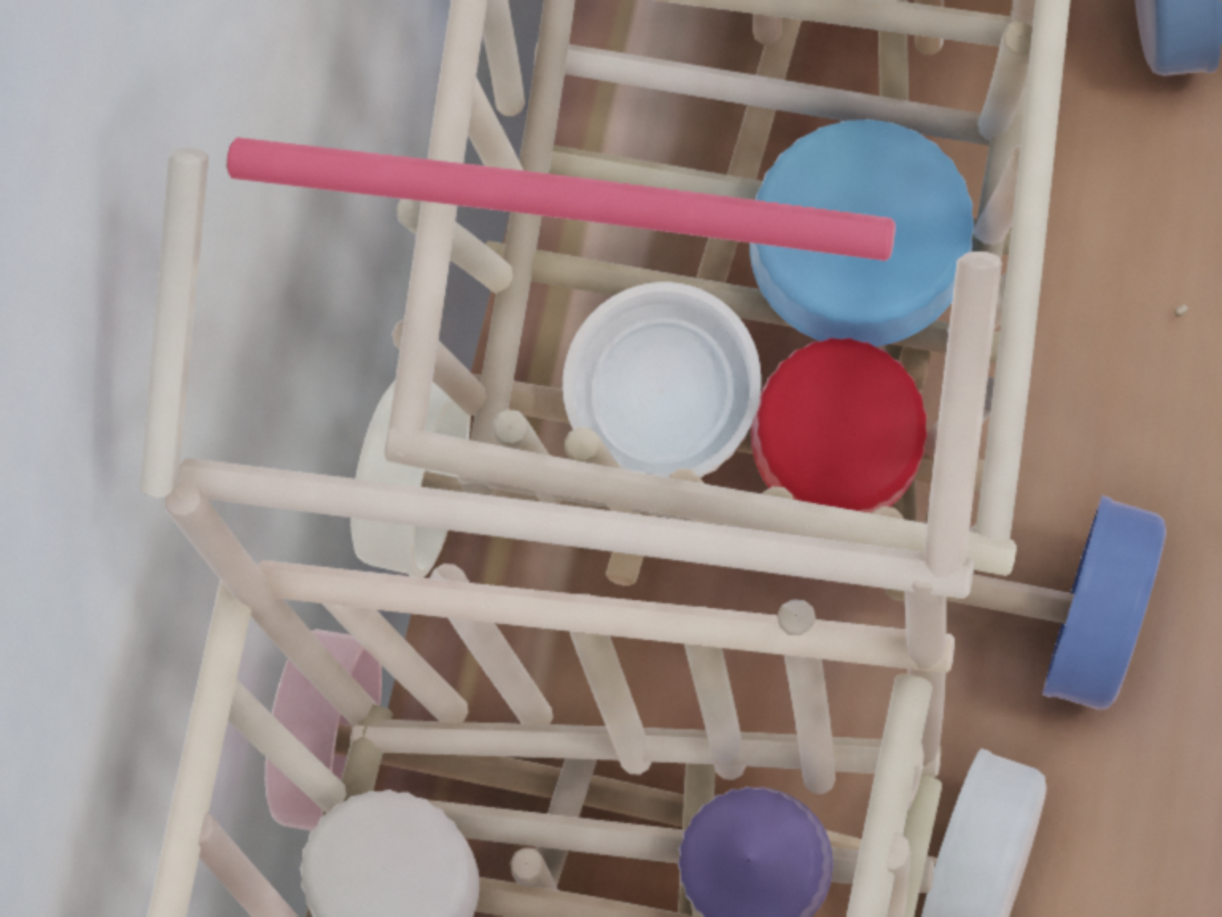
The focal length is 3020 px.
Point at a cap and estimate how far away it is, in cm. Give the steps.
Position in the image: (778, 871)
Endpoints: (679, 851), (832, 851)
Size in the image = 832 − 679 = 153 px
Actual size ≈ 2.1 cm
Depth = focal length × actual size ÷ size in the image = 3020 × 2.1 ÷ 153 = 41.5 cm
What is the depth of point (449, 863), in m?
0.417
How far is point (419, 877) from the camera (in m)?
0.417
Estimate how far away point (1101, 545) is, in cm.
45.0
